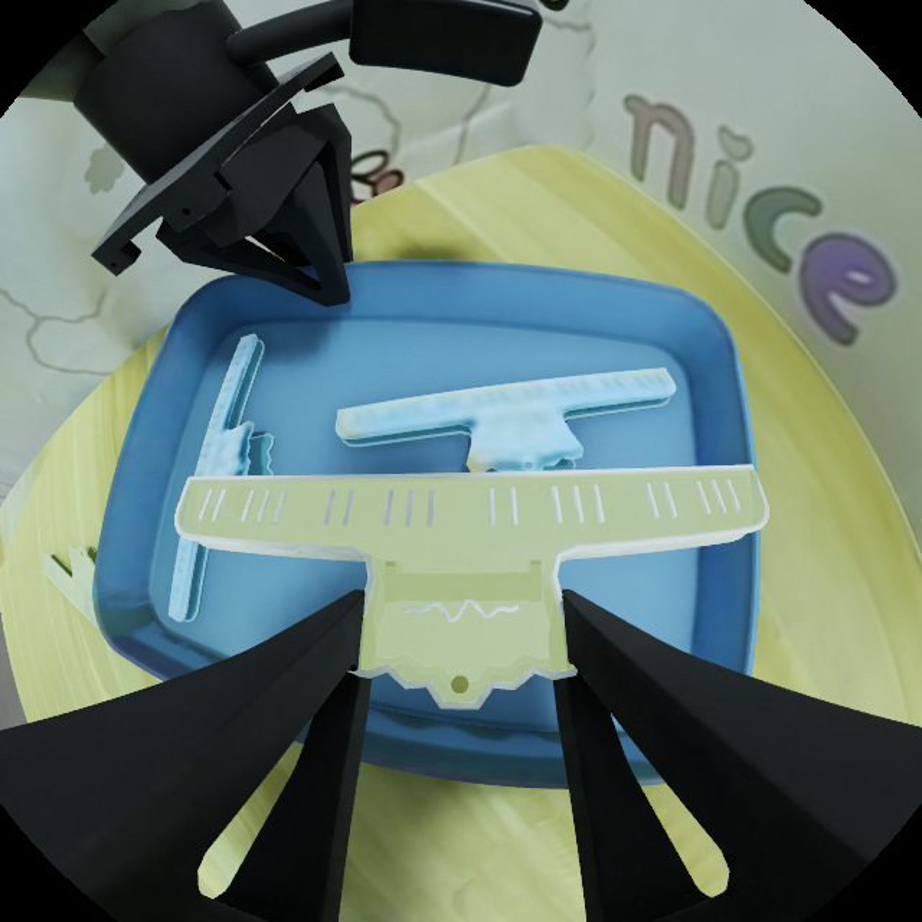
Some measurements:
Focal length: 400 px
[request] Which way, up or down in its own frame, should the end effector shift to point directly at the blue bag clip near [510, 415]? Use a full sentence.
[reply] In the gripper frame, the vertical direction toward the blue bag clip near [510, 415] is up.
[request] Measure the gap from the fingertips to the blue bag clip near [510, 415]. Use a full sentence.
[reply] Right now, the blue bag clip near [510, 415] is 9.1 cm from the gripper tips.
